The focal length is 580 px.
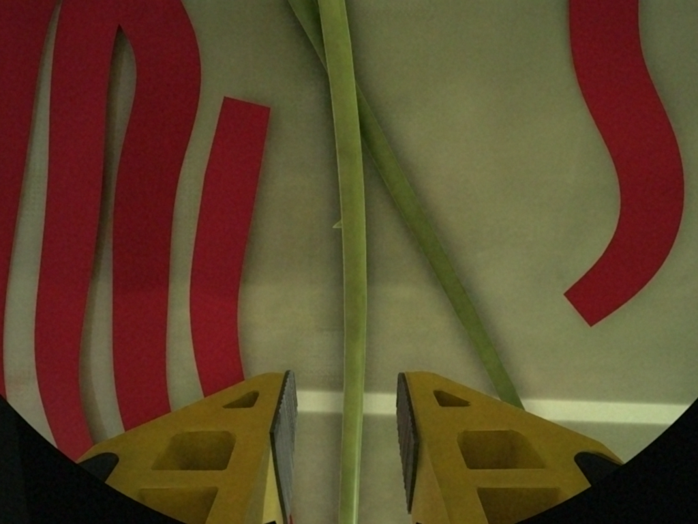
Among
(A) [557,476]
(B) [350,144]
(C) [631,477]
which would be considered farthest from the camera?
(B) [350,144]

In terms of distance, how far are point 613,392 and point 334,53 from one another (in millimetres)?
104

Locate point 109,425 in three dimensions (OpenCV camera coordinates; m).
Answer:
(-0.061, 0.041, 0.146)

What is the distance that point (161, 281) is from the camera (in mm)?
130

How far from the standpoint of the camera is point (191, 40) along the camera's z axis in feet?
0.36

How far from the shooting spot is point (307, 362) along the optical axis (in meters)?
0.14

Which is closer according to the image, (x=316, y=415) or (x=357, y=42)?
(x=357, y=42)

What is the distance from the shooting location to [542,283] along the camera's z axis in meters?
0.13

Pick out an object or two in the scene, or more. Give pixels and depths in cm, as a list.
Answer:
- rose [352,410]: 13.1 cm
- red ribbon [80,54]: 11.1 cm

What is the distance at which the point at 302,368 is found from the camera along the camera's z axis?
0.14 metres

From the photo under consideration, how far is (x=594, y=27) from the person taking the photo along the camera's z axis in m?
0.11

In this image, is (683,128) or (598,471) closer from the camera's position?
(598,471)

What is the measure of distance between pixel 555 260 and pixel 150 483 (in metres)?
0.09

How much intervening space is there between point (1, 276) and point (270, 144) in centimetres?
6.8

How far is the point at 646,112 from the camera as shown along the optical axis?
0.372ft

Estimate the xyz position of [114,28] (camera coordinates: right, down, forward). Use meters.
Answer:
(-0.043, -0.043, 0.107)

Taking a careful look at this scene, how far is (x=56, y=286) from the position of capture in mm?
130

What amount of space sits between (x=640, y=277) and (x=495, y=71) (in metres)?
0.06
